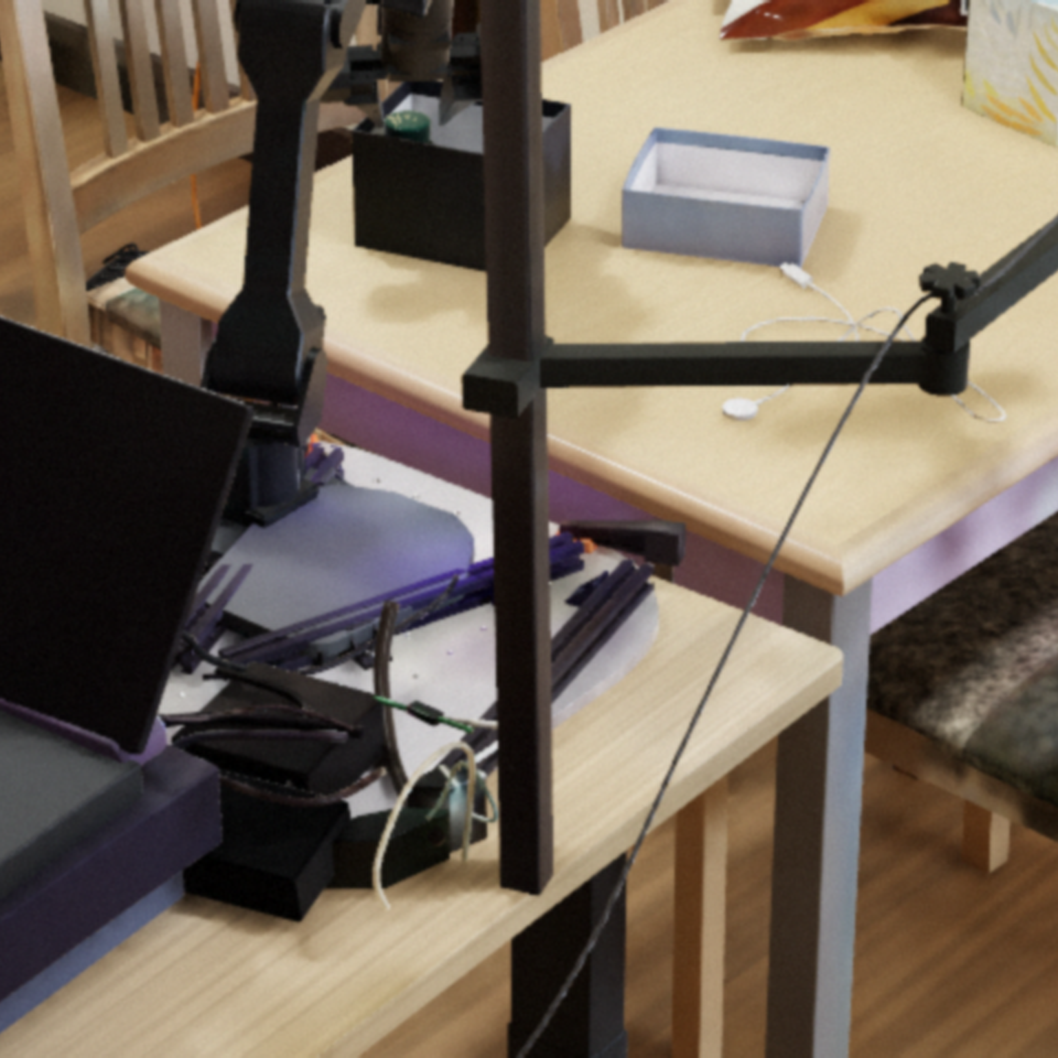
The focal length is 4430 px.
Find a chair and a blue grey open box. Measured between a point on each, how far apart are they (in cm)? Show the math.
Chair: pixel (36, 122), depth ≈ 424.7 cm
Blue grey open box: pixel (750, 219), depth ≈ 370.2 cm
Gap in the image plane ≈ 67.5 cm
Depth gap = 424.7 - 370.2 = 54.5 cm
Distance = √(gap in the image plane² + depth gap²) = √(67.5² + 54.5²) = 86.8 cm
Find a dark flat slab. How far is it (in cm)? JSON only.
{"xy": [45, 913], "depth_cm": 284.1}
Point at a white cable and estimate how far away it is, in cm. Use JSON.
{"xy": [796, 276], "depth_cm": 369.0}
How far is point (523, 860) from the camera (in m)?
2.994
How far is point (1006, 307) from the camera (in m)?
2.851
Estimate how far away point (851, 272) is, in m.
3.715
